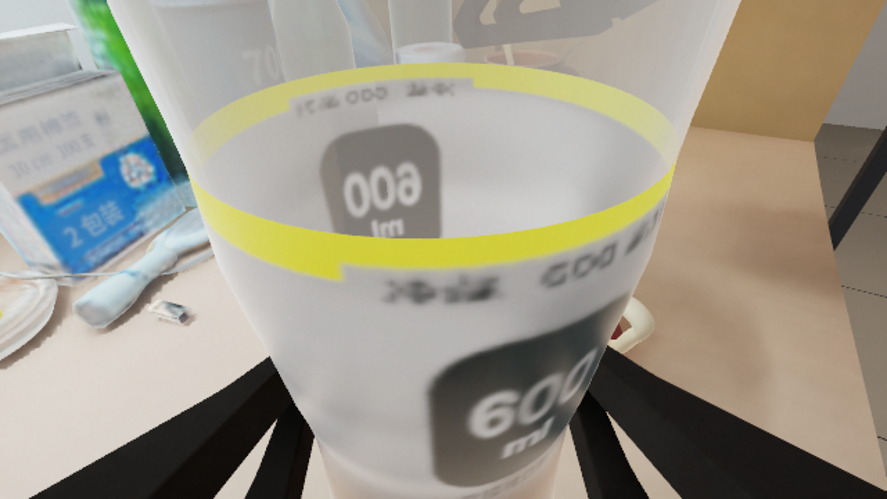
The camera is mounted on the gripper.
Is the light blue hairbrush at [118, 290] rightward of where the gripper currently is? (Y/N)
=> N
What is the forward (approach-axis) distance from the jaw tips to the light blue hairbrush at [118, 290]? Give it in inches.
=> Estimated 5.7 in.
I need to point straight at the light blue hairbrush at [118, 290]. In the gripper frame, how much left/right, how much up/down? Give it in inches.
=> The gripper should go 8.5 in to the left and 3.3 in down.
